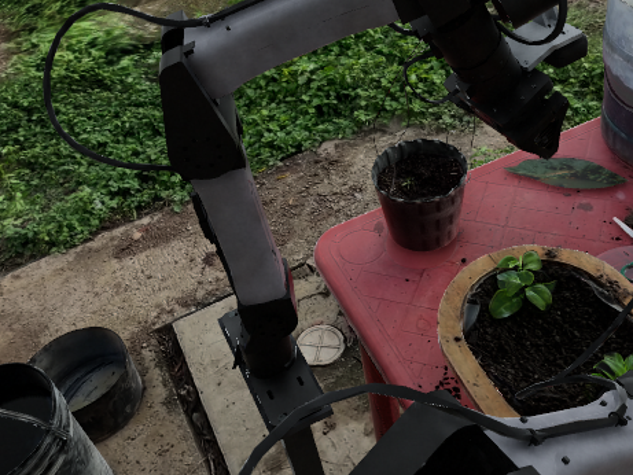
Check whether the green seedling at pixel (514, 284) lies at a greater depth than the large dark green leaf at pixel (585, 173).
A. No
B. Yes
A
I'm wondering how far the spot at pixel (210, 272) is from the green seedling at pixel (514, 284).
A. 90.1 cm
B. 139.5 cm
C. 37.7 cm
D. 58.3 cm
B
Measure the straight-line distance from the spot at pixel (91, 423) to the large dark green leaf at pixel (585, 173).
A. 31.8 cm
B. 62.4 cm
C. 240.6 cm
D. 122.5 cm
D
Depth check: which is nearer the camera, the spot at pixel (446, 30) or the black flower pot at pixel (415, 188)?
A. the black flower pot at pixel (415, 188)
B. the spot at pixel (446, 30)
B
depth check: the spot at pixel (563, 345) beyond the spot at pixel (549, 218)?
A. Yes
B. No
B
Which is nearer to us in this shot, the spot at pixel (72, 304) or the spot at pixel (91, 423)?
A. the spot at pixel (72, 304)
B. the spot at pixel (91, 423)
B
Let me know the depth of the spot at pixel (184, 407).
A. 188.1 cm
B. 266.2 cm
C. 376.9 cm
A
